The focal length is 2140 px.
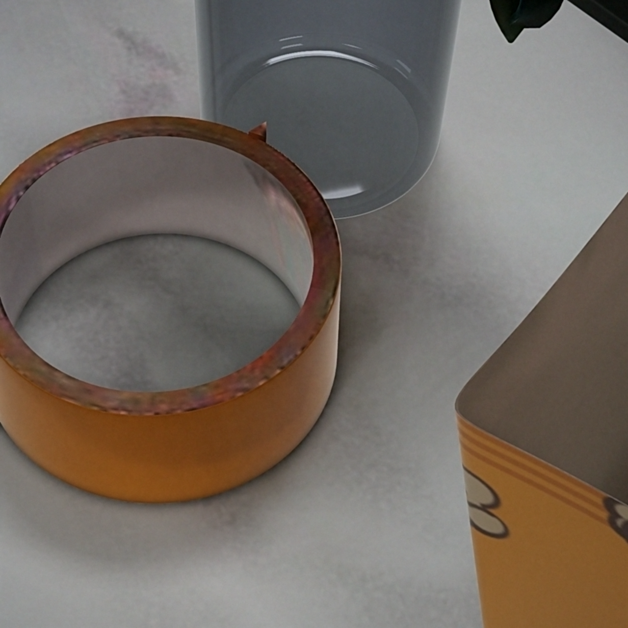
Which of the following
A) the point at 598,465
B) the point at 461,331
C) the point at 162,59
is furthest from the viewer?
the point at 162,59

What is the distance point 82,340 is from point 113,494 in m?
0.05

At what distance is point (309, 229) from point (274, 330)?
0.04 m

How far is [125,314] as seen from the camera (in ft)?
1.88

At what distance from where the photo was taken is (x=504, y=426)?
382 millimetres

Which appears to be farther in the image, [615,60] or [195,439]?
[615,60]

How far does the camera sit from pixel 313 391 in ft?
1.77

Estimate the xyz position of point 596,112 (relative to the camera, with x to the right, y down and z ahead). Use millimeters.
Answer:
(81, -58, 619)

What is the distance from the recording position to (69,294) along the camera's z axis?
0.57m

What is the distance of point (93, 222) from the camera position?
1.888 feet

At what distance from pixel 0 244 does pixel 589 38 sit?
20.0 centimetres

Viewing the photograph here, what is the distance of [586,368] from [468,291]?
0.17 metres

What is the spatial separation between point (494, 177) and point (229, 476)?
4.97 inches

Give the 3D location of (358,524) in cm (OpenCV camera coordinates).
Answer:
(1.1, 5.3, 53.8)

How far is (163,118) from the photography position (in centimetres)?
55.5

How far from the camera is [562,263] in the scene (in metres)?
0.59

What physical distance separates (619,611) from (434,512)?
6.33 inches

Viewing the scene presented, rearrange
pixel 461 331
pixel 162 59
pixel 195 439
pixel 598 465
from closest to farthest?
pixel 598 465
pixel 195 439
pixel 461 331
pixel 162 59

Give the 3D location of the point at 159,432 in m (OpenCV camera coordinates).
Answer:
(-0.037, 0.028, 0.509)

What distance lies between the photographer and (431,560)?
0.53 m

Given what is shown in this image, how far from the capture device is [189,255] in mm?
584

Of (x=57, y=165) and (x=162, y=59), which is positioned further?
(x=162, y=59)

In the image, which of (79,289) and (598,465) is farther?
(79,289)
